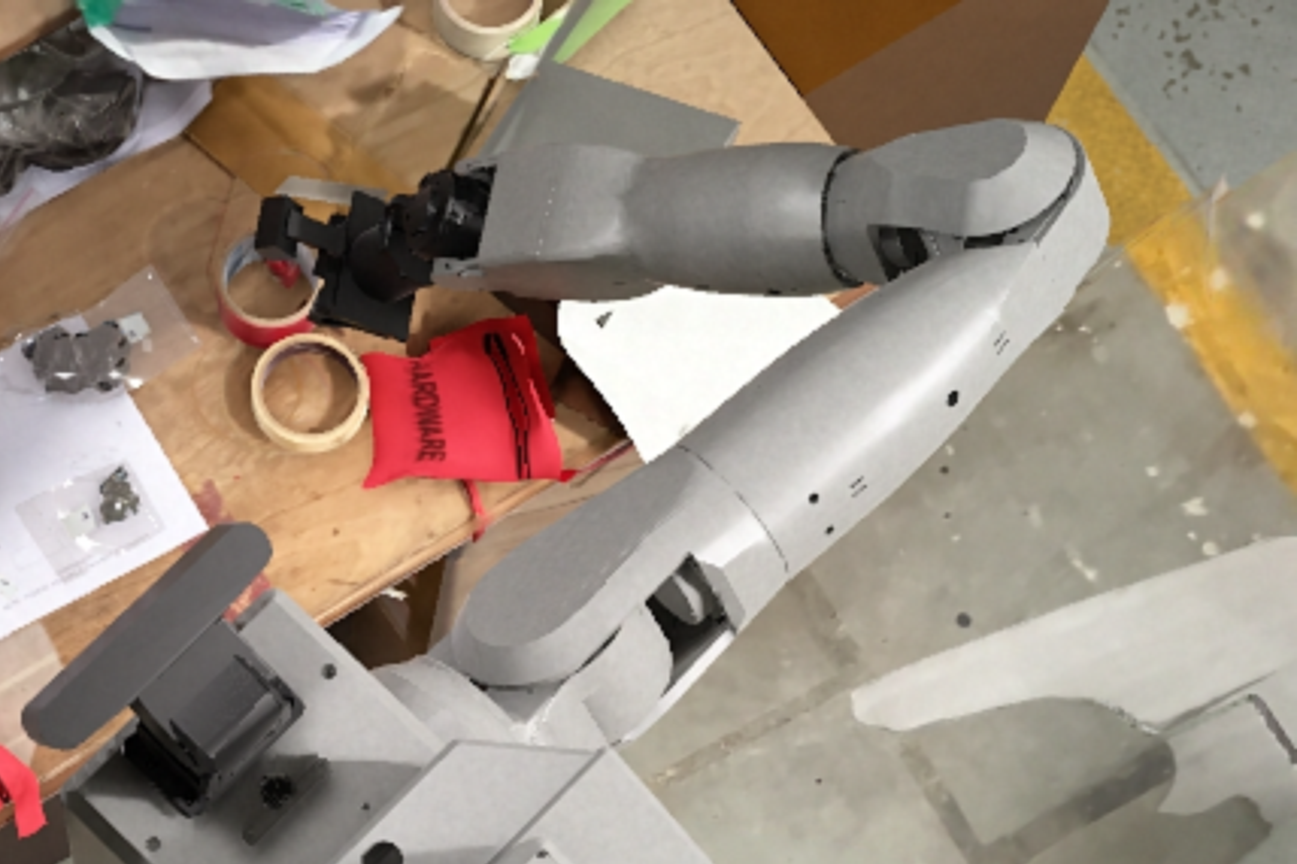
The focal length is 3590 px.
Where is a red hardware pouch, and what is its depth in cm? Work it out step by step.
Position in the image: (434, 432)
Edges: (370, 410), (542, 405)
Size in pixels = √((542 − 370)² + (410 − 405)²) = 172 px
Real size ≈ 14.5 cm
Depth = focal length × real size / size in pixels = 3590 × 14.5 / 172 = 302.6 cm
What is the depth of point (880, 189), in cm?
236.1
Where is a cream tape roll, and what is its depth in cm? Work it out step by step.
Position in the image: (483, 40)
Edges: (436, 30), (530, 30)
Size in pixels = 530 − 436 = 94 px
Real size ≈ 7.9 cm
Depth = focal length × real size / size in pixels = 3590 × 7.9 / 94 = 301.7 cm
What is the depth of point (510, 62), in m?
2.98
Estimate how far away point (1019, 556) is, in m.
3.72
